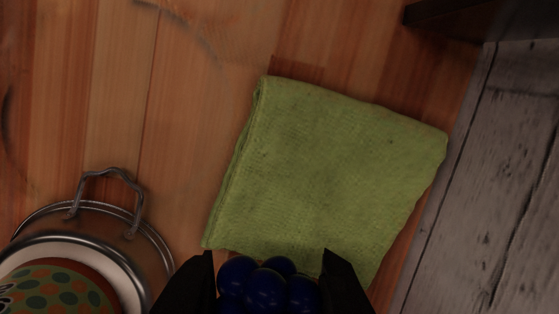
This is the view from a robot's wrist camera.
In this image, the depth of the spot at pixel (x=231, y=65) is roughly 18.4 cm.
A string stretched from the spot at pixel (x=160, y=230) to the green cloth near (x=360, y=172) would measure 12.0 cm.
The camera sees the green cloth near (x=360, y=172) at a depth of 19.0 cm.
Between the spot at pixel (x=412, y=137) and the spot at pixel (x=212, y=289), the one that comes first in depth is the spot at pixel (x=212, y=289).
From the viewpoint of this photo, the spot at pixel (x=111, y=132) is 19.0 cm away.
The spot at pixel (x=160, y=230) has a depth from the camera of 20.6 cm.
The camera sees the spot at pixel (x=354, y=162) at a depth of 18.8 cm.
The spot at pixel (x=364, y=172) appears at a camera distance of 19.0 cm.
